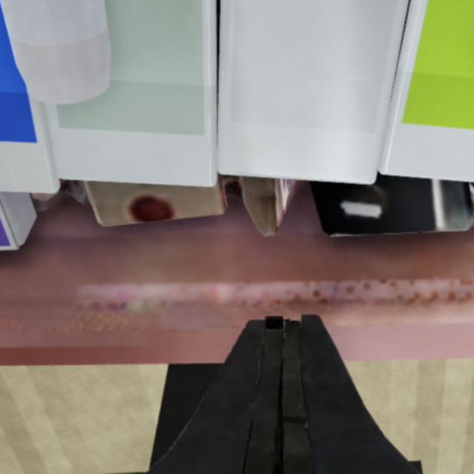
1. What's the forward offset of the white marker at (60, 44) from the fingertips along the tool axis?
0.8 centimetres in the pointing direction.
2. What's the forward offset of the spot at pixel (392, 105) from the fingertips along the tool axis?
2.2 centimetres in the pointing direction.
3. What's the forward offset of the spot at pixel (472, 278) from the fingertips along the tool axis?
2.2 centimetres in the pointing direction.
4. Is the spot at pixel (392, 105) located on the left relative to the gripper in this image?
No
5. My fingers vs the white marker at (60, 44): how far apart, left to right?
Roughly 2.7 centimetres left for the white marker at (60, 44).
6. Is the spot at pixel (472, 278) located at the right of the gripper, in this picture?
Yes
